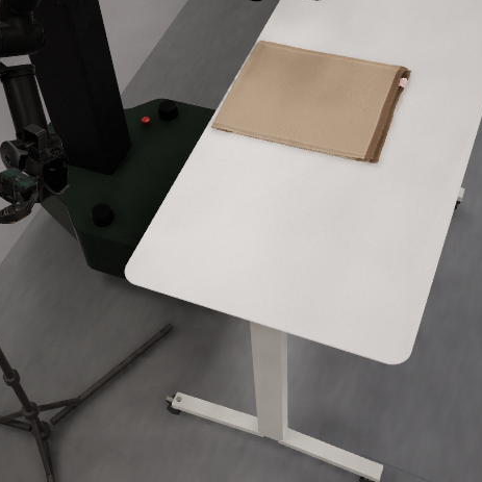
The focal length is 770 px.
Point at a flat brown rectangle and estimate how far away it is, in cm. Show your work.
Location: (318, 118)
Edges: (235, 81), (392, 116)
Apparent size = √((392 - 235)² + (116 - 81)²) = 161 px
Real size ≈ 38.8 cm
Depth = focal length × real size / apparent size = 770 × 38.8 / 161 = 185.6 cm
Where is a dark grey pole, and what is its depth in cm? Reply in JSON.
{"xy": [41, 431], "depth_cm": 219.7}
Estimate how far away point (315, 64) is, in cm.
193.5
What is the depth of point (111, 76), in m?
2.247
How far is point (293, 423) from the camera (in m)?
2.200
